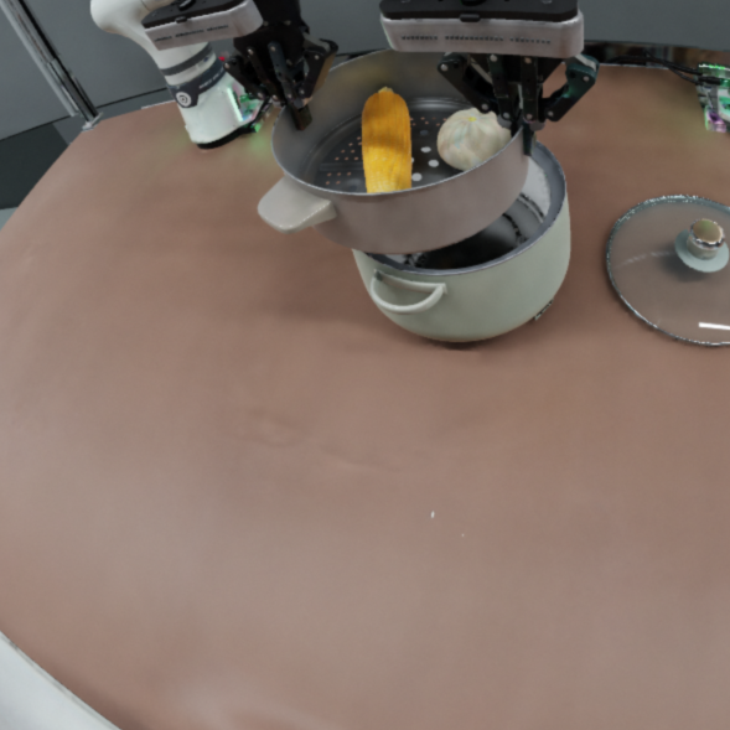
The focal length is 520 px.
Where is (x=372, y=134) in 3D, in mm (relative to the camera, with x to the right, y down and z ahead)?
(6, -219, 457)

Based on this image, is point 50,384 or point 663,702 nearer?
point 663,702

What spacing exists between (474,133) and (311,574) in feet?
1.500

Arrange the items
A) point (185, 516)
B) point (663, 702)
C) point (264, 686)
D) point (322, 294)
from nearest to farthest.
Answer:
point (663, 702), point (264, 686), point (185, 516), point (322, 294)

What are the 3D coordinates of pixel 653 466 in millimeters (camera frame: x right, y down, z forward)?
(278, 105, 441)

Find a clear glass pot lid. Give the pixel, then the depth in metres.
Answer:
[664,239], 0.523 metres

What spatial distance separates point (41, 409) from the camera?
0.725 metres

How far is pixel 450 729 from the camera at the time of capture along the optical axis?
0.378 m

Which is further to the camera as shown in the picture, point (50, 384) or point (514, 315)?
point (50, 384)

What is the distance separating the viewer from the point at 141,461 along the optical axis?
0.618 meters

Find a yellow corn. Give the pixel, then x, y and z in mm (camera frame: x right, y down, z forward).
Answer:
(391, 141), at (23, -206, 445)

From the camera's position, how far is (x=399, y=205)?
0.383 metres

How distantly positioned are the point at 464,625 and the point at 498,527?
0.099 meters

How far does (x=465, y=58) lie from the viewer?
347 millimetres

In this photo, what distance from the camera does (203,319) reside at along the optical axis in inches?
28.08

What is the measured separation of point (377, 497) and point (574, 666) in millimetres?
254

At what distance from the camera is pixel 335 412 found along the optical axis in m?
0.577

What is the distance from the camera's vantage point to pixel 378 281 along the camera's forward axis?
49.8 cm

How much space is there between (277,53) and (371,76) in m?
0.143
